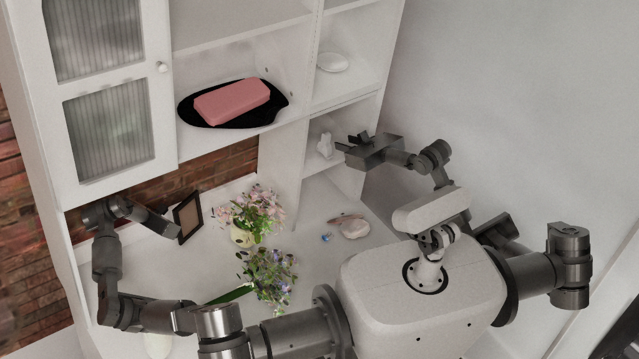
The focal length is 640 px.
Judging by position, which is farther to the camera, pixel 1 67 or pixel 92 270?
pixel 92 270

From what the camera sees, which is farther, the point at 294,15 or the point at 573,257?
the point at 294,15

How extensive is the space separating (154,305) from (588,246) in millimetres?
945

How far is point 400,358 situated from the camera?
123.8 cm

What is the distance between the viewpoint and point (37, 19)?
1.141 meters

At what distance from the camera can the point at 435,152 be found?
172.4cm

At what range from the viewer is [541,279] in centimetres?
136.9

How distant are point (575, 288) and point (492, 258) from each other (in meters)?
0.237

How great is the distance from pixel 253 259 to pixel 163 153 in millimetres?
533

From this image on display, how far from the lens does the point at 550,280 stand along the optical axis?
1.376 meters

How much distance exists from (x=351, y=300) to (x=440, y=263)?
18.0cm

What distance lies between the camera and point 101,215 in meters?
1.628

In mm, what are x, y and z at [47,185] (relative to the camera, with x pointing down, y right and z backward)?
(13, -604, -1429)

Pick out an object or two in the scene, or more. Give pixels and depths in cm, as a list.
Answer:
- white cabinet door [127,108]: 139.8 cm
- pink rectangular block [228,100]: 174.2 cm
- white lumpy disc [354,226]: 220.0 cm
- black flat slab [274,105]: 179.9 cm

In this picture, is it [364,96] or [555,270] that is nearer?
[555,270]

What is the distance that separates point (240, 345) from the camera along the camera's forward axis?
1164 mm

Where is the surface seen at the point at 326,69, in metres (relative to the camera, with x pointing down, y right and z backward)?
(-0.329, 0.020, -1.921)

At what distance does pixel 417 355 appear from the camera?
4.113ft
